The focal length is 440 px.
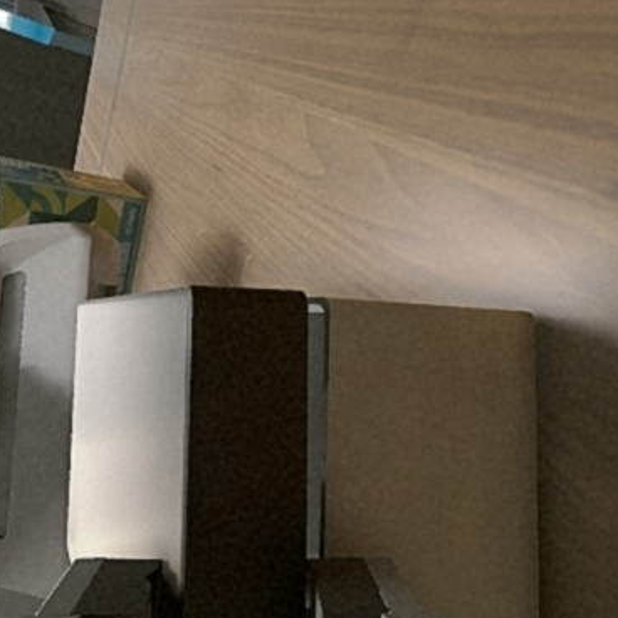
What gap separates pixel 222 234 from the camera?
0.290 metres

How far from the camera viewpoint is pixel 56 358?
22.6cm

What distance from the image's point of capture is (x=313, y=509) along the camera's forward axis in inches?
8.13

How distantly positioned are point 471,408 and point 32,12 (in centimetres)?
191.0

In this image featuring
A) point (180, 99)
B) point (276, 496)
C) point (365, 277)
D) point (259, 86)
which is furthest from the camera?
point (180, 99)

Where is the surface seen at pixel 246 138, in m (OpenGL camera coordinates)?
(-0.042, 0.109, -0.270)

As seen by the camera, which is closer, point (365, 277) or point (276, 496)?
point (276, 496)

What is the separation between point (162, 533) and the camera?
0.078 meters

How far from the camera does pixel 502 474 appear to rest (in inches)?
4.90

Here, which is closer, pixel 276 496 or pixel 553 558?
pixel 276 496

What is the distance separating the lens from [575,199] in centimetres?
12.9

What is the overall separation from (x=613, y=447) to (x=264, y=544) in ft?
0.313

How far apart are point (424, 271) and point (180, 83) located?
12.18 inches

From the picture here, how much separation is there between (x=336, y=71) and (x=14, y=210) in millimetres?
305

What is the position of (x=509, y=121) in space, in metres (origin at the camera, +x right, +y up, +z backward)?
(0.062, 0.060, -0.143)

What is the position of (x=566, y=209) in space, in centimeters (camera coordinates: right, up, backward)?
(7.0, 2.9, -13.1)

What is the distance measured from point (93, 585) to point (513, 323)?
114mm

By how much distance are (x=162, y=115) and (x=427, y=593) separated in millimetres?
417

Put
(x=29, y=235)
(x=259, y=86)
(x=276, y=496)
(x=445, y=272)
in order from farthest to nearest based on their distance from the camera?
(x=259, y=86)
(x=29, y=235)
(x=445, y=272)
(x=276, y=496)

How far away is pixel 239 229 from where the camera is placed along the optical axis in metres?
0.272

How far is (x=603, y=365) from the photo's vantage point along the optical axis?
4.90 inches

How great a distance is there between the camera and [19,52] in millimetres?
1421

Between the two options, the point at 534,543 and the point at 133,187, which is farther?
the point at 133,187
